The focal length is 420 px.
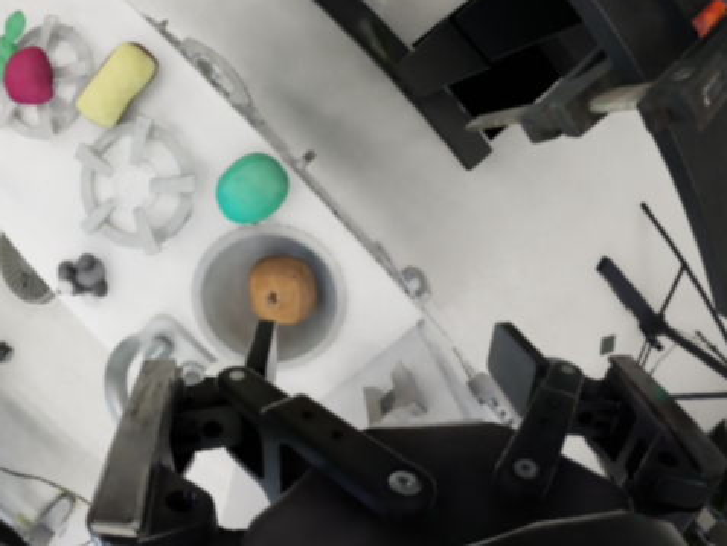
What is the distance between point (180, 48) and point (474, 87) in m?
0.568

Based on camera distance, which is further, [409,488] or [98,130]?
[98,130]

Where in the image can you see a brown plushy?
[275, 298]

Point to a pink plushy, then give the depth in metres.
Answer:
(32,69), 0.272 metres

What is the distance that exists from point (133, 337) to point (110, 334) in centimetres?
13.3

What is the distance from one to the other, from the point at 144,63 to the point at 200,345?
298 millimetres

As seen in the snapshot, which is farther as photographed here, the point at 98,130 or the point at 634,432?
the point at 98,130

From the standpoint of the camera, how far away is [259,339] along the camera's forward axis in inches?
5.29

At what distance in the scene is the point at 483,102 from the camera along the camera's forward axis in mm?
779

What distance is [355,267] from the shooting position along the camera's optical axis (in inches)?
16.78

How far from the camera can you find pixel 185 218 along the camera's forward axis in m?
0.380

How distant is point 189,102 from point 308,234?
0.177 m

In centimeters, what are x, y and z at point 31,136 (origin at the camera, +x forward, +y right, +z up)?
(33.1, -35.2, 14.7)

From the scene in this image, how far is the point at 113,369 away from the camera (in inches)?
11.11

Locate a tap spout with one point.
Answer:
(116, 398)

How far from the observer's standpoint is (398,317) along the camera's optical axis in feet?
1.470

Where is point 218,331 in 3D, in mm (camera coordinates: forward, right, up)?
(440, -159, -66)

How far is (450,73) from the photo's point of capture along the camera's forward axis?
0.534m

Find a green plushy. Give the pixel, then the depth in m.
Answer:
(241, 195), 0.333 m

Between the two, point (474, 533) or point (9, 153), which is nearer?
point (474, 533)

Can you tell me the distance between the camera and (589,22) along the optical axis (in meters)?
0.152
